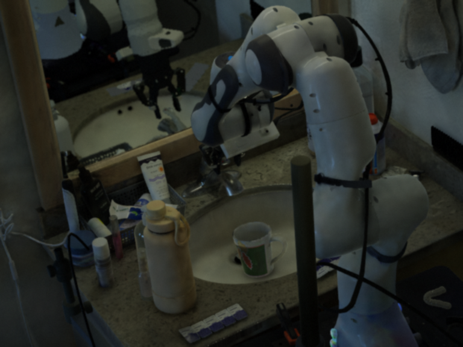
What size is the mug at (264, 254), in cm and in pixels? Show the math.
Real size ≈ 12.9 cm
Endpoints: (253, 221), (270, 272)
Apparent size = √((270 − 253)² + (272 − 221)²) = 54 px
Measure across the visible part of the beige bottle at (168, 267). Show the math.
Real size ≈ 9.1 cm
Endpoints: (149, 271), (191, 264)
Apparent size = √((191 − 149)² + (271 − 264)²) = 43 px
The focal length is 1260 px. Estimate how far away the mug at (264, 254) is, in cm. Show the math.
Depth = focal length × real size ÷ apparent size = 1260 × 12.9 ÷ 54 = 301.0 cm
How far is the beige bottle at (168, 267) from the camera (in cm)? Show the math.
Depth = focal length × real size ÷ apparent size = 1260 × 9.1 ÷ 43 = 266.7 cm
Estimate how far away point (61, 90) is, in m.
2.834
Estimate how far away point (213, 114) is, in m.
2.603
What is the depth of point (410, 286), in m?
2.724
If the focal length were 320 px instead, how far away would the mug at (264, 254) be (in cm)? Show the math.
Depth = focal length × real size ÷ apparent size = 320 × 12.9 ÷ 54 = 76.4 cm
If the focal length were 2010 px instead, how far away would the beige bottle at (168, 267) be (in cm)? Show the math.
Depth = focal length × real size ÷ apparent size = 2010 × 9.1 ÷ 43 = 425.4 cm
